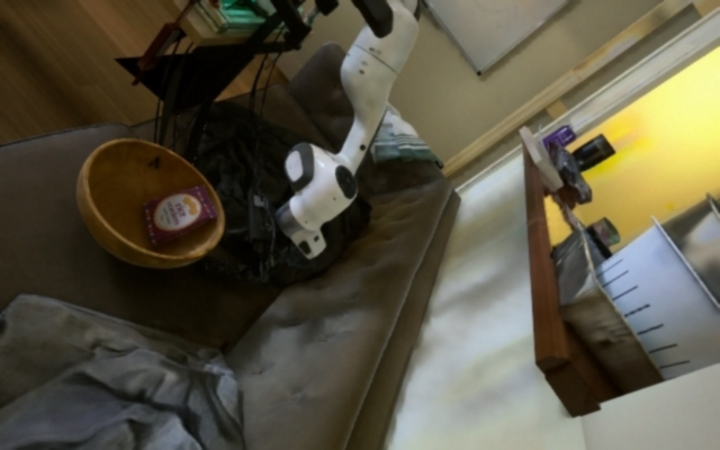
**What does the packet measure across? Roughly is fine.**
4 inches.

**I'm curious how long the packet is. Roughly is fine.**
5 inches.

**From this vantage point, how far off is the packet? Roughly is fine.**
37 inches.

